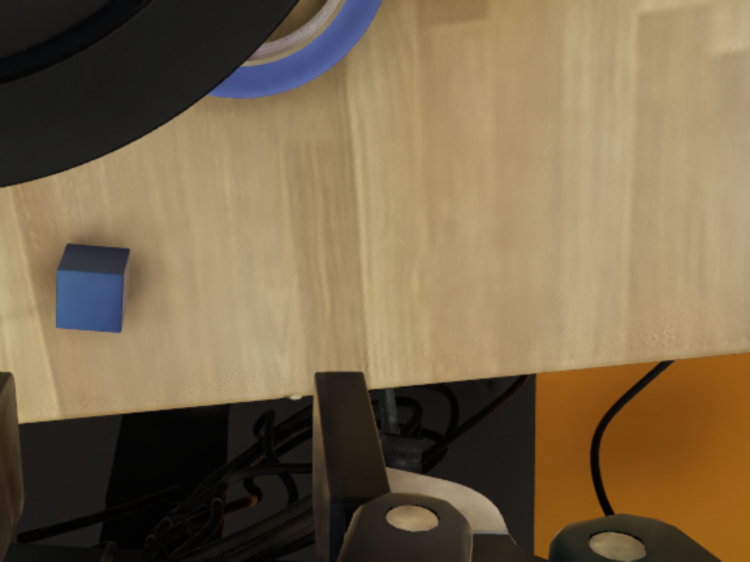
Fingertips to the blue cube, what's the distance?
26.2 centimetres
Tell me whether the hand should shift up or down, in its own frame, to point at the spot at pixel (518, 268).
Down
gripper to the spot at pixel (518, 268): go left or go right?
Right
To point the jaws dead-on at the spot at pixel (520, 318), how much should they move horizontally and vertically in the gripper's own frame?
12.4 centimetres to the right and 8.3 centimetres down
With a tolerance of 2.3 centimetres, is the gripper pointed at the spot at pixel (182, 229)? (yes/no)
No
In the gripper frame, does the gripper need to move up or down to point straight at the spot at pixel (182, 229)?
Down
